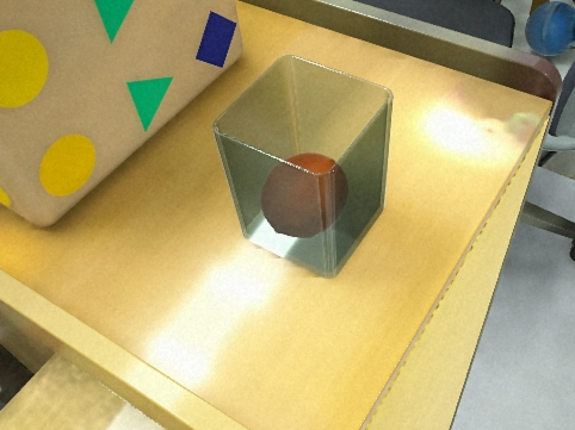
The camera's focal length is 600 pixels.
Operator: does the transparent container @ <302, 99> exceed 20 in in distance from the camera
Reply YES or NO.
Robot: NO
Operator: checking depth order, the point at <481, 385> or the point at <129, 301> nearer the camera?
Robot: The point at <129, 301>
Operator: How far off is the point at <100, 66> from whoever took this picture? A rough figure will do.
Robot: Approximately 12 in
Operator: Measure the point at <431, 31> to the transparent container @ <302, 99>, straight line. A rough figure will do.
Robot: Approximately 5 in
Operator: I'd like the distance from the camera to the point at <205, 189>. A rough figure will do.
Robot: Approximately 13 in
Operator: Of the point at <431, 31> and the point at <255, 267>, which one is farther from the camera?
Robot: The point at <431, 31>
